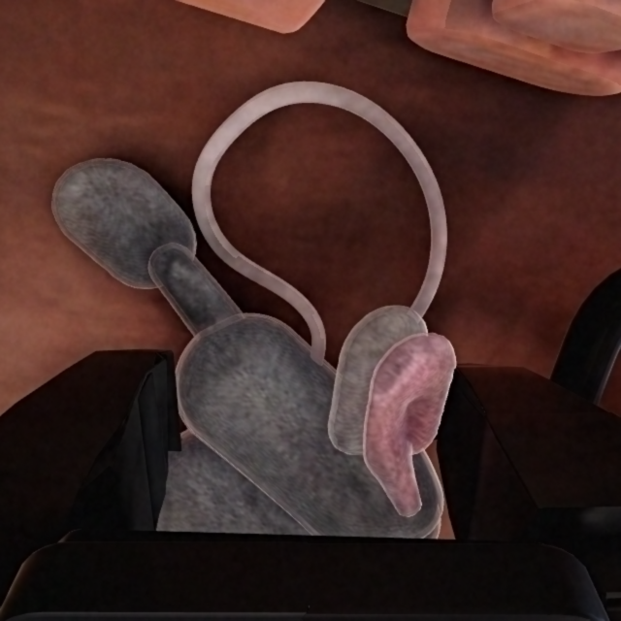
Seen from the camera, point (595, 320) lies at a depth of 3.5 inches.
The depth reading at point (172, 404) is 3.7 inches.
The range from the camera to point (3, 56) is 3.8 inches.
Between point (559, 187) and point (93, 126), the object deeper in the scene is point (559, 187).
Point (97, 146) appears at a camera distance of 4.1 inches.
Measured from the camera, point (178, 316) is 4.6 inches away.
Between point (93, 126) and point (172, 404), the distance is 2.0 inches.
